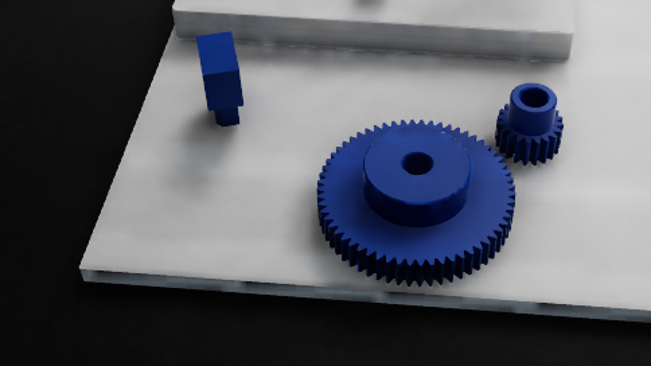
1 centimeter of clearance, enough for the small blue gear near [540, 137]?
no
